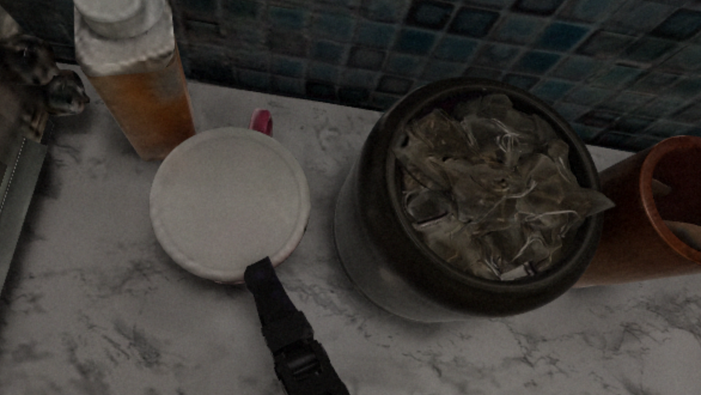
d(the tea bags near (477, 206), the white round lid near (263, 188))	146 millimetres
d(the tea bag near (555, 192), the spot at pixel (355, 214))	125 millimetres
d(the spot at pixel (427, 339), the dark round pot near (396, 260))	157 millimetres
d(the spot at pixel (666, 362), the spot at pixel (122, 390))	476 millimetres
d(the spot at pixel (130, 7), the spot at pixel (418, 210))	202 millimetres
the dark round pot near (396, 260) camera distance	285 millimetres
